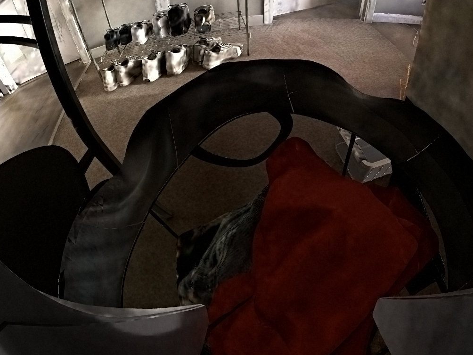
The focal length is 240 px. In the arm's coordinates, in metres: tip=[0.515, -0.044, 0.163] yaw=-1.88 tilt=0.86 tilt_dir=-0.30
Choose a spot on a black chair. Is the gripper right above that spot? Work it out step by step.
Black chair: pixel (34, 182)
Where the gripper would land: (281, 314)
Offset right in the image ≈ -0.368 m
Offset up in the image ≈ 0.111 m
Image right, in the arm's axes = (cos(yaw), sin(yaw)) = (cos(-1.88), sin(-1.88)) = (-0.304, -0.953)
Image up, in the arm's axes = (-sin(yaw), cos(yaw)) = (0.953, -0.304)
Move = offset right · image right + offset up · image up = -0.368 · (-0.304, -0.953) + 0.111 · (0.953, -0.304) = (0.218, 0.317) m
Target = tip + move = (0.515, -0.044) + (0.218, 0.317) = (0.733, 0.273) m
Distance to move = √(0.218² + 0.317²) = 0.385 m
Lined up (within 0.02 m)? 0.385 ≥ 0.02, so no
